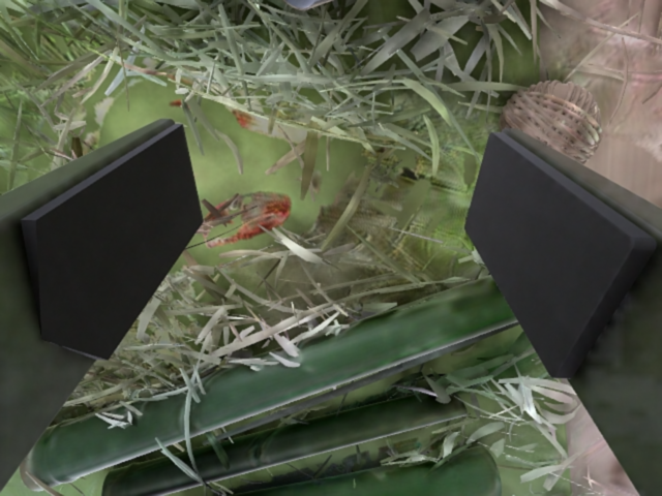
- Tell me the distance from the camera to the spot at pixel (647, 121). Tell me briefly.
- Looks like 215 millimeters.
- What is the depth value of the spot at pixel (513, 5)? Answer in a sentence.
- It's about 167 millimeters away.
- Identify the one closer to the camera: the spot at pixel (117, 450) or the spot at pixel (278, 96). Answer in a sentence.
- The spot at pixel (278, 96) is closer to the camera.
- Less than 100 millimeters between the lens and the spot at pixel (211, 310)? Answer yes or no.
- No
